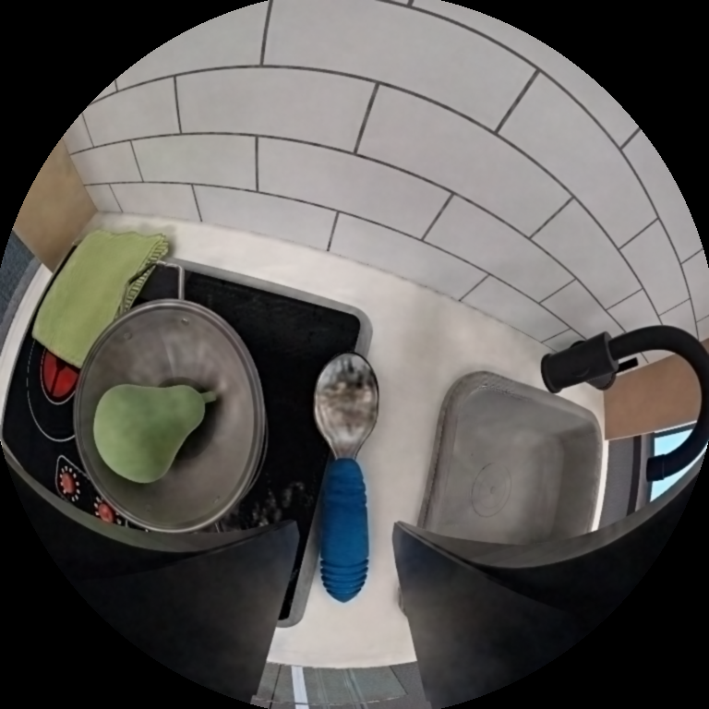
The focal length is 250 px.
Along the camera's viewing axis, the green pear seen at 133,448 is 2.2 inches out.
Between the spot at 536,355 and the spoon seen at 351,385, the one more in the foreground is the spoon seen at 351,385.
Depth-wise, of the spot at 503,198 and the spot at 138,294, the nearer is the spot at 503,198.
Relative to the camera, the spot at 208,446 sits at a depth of 3.8 inches.
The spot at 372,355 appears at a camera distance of 5.4 inches.
